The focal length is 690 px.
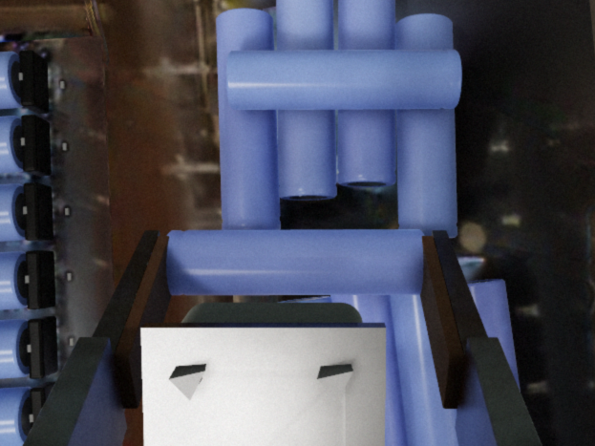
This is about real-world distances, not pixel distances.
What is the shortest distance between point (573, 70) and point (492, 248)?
67mm

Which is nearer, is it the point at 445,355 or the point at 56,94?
the point at 445,355

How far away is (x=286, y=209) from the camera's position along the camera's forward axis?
23.0 centimetres

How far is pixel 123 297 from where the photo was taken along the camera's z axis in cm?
15.9

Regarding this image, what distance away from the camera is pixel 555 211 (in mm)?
228

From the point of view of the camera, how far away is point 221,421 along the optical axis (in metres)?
0.079

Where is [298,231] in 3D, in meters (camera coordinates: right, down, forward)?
(0.000, 0.002, 0.183)

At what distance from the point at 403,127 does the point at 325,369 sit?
0.493 feet

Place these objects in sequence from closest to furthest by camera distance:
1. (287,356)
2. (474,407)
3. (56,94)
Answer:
(287,356) < (474,407) < (56,94)

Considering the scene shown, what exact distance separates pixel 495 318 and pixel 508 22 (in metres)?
0.100

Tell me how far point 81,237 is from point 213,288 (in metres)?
0.065

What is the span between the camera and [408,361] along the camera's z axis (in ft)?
0.691

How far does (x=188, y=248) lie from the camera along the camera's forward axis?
0.179 m

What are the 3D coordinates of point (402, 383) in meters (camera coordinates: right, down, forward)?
(0.032, 0.049, 0.214)

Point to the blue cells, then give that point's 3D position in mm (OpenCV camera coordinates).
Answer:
(304, 146), at (2, -23, 213)

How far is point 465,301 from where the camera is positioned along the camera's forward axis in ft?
0.510

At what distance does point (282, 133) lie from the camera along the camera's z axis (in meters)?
0.217

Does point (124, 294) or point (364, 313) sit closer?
point (124, 294)
